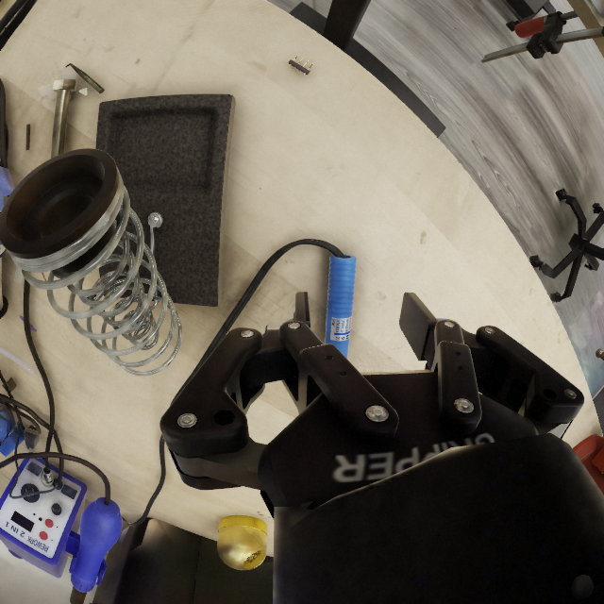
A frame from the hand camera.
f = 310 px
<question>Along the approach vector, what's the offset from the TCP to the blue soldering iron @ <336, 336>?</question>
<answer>1.4 cm</answer>
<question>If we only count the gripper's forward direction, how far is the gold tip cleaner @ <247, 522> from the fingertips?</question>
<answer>1.7 cm</answer>
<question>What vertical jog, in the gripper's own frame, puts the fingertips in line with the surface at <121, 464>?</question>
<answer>down: 21.1 cm</answer>
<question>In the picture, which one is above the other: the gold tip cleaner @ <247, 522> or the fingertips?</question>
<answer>the fingertips</answer>
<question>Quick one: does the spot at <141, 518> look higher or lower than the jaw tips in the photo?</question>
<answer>lower</answer>
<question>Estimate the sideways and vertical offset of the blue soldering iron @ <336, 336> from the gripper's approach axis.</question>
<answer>left: 0.7 cm, down: 2.8 cm</answer>
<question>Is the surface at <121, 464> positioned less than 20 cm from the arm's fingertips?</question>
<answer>nope</answer>
